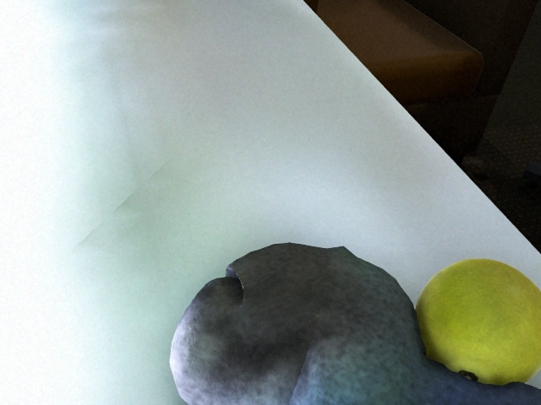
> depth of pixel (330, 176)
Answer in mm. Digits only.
441
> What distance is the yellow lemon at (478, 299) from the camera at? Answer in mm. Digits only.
268
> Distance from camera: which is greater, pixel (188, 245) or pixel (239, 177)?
pixel (239, 177)
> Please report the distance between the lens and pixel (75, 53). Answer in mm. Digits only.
566
